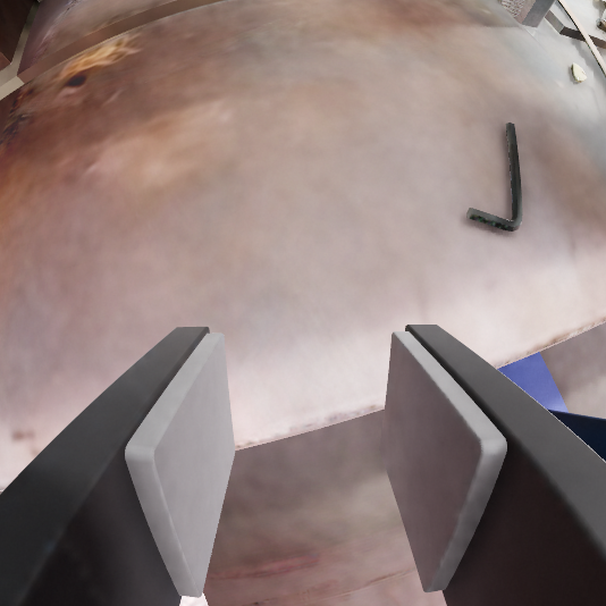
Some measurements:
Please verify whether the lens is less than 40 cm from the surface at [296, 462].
no

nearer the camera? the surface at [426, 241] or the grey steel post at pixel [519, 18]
surface at [426, 241]

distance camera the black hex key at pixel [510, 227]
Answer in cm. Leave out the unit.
16.4

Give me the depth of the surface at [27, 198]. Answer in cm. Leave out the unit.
16.8

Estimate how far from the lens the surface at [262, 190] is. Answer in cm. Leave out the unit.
16.9

